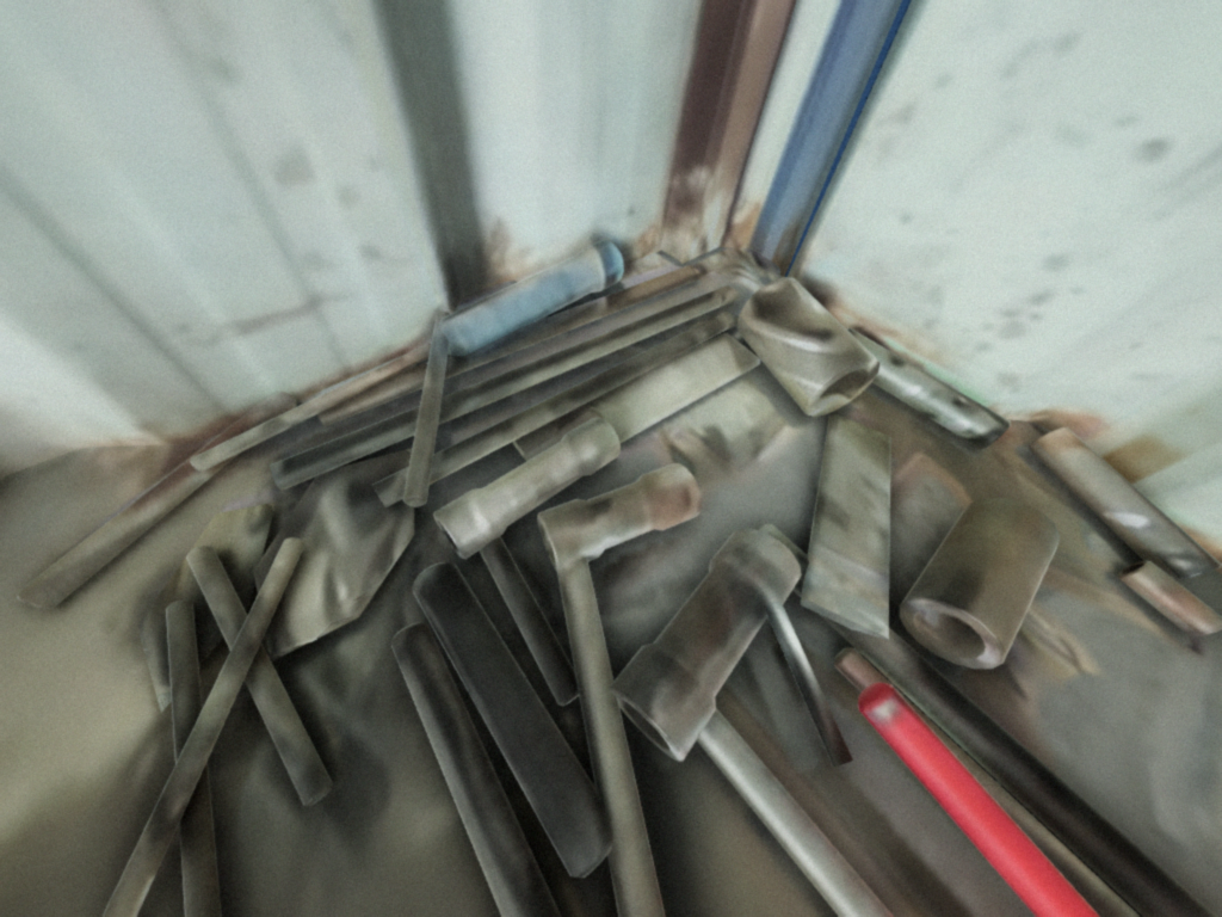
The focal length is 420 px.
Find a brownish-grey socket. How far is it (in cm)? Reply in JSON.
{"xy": [980, 565], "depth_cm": 14.4}
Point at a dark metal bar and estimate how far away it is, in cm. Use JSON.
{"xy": [571, 800], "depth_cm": 10.9}
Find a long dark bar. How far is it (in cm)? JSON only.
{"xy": [1072, 822], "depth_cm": 12.0}
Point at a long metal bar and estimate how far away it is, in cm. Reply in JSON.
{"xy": [617, 336], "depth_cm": 22.6}
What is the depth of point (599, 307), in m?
0.242
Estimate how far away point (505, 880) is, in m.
0.101
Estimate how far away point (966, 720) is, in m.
0.132
